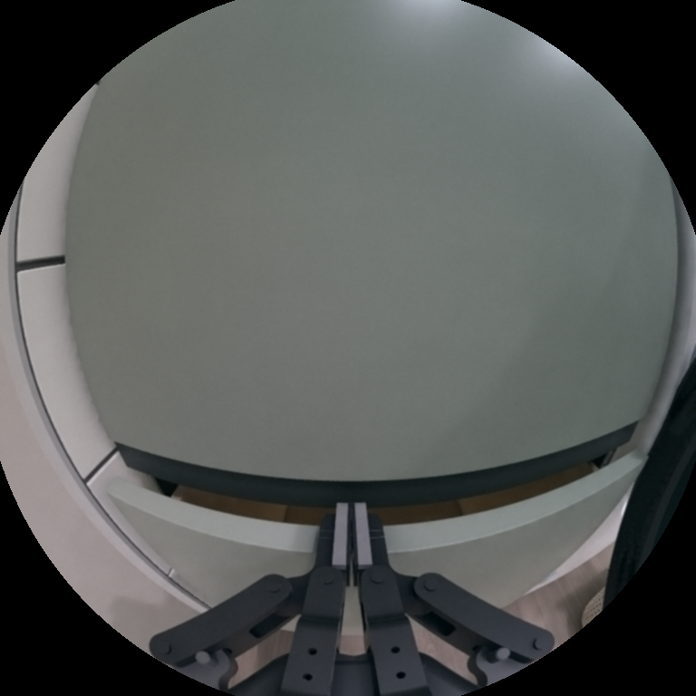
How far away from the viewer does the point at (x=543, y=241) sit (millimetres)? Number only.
75

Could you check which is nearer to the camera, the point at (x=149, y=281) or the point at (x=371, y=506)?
point at (x=149, y=281)

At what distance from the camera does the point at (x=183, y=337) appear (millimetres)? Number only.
89

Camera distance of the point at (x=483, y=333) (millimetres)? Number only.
88

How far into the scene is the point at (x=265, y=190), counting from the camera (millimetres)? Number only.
73

